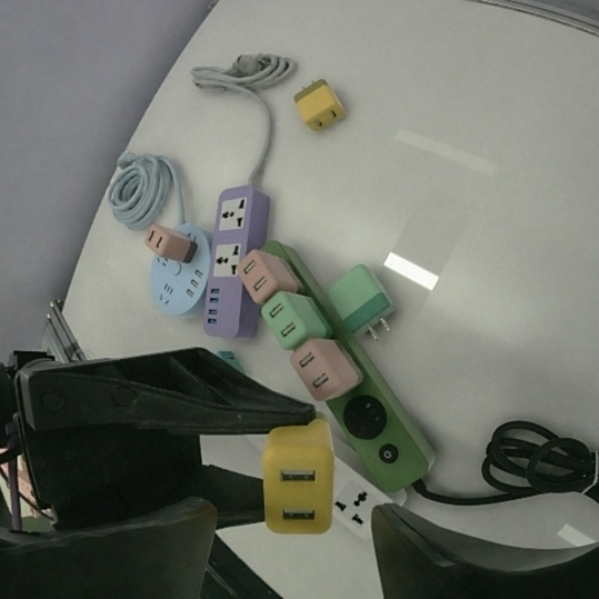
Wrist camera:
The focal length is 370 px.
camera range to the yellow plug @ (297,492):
12 cm.
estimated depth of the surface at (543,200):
25 cm.
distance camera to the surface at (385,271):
31 cm.
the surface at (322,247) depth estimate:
35 cm.
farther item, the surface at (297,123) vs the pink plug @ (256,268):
The surface at (297,123).
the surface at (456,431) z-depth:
27 cm.
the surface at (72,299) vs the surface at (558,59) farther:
The surface at (72,299).
